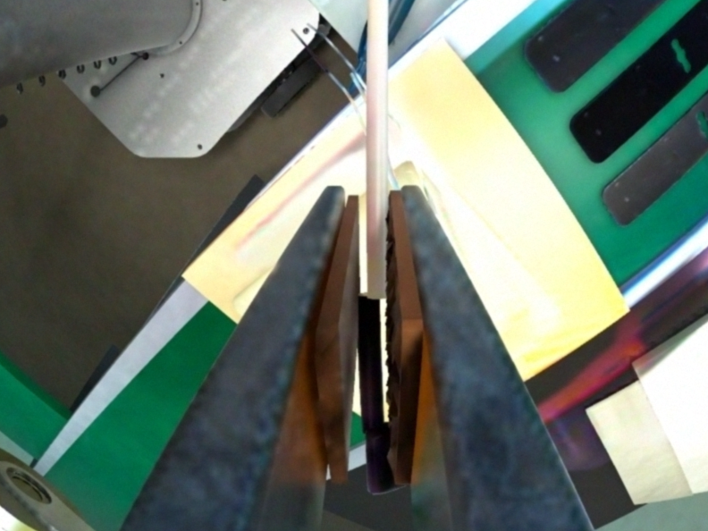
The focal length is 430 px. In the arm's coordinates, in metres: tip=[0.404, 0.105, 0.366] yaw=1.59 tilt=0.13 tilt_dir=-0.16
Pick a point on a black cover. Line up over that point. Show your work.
Black cover: pixel (566, 58)
Spot straight below the gripper: (385, 59)
Error right in the image ≈ 0.201 m
Error up in the image ≈ 0.014 m
Image right, in the arm's axes = (cos(yaw), sin(yaw)) = (cos(1.59), sin(1.59)) = (-0.019, 1.000)
Image up, in the arm's axes = (-sin(yaw), cos(yaw)) = (-1.000, -0.019)
Move = error right × image right + error up × image up = 0.201 × (-0.019, 1.000) + 0.014 × (-1.000, -0.019) = (-0.018, 0.201) m
Target = tip + move = (0.404, 0.105) + (-0.018, 0.201) = (0.386, 0.306) m
Length of the move = √((-0.018)² + 0.201²) = 0.202 m
Lined up already (within 0.02 m)? 0.202 ≥ 0.02, so no
